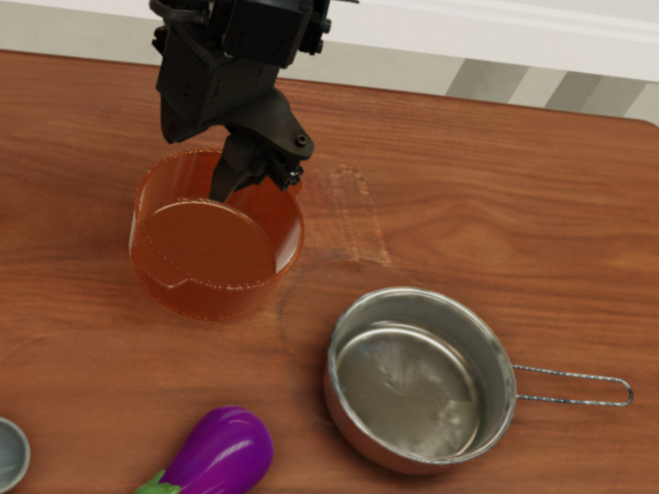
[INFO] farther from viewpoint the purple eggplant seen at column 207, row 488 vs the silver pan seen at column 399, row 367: the silver pan
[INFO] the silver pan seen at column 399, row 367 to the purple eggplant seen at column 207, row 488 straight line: 5.2 inches
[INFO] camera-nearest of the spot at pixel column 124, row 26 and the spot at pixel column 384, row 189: the spot at pixel column 384, row 189
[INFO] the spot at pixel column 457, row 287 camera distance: 27.1 inches
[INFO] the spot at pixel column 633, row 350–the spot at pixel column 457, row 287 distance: 4.3 inches
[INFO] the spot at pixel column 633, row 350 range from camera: 27.6 inches
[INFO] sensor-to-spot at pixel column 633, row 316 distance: 28.2 inches
